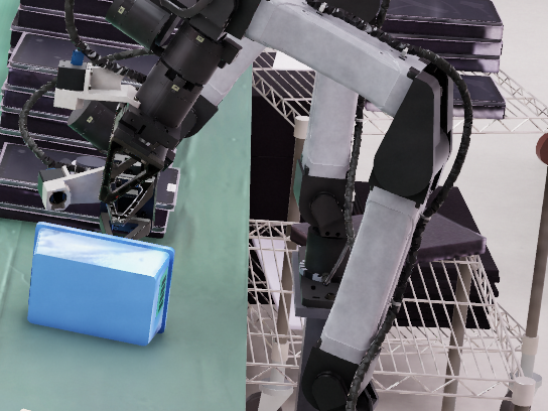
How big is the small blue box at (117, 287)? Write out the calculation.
Physical size ≈ 17.3 cm
Edge pixels: (31, 271), (169, 298)
Apparent size = sqrt((169 - 31)^2 + (298 - 271)^2) = 141 px
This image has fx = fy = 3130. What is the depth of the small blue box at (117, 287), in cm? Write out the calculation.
Distance from the camera = focal length * physical size / apparent size = 3130 * 17.3 / 141 = 384.0 cm
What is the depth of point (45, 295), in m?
3.764
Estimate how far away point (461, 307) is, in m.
4.750
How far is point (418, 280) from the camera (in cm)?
544.1
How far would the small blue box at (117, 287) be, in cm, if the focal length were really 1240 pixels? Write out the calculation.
Distance from the camera = focal length * physical size / apparent size = 1240 * 17.3 / 141 = 152.1 cm
